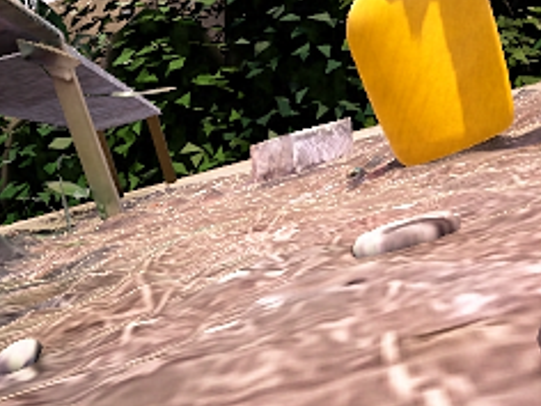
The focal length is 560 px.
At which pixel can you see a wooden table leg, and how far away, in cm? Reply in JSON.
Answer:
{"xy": [83, 138], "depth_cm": 126.7}

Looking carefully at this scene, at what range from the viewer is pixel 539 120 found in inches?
24.46

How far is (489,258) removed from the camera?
189 millimetres

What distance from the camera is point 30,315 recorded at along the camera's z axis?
1.040 ft

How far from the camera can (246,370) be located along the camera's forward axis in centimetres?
14.4

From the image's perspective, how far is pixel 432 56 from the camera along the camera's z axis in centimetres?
52.8

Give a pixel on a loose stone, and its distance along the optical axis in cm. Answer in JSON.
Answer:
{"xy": [402, 237], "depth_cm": 23.4}

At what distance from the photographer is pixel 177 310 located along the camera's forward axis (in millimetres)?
238

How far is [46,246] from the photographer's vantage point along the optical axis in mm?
805

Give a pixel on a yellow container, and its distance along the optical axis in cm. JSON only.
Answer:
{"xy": [411, 79], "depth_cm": 53.9}
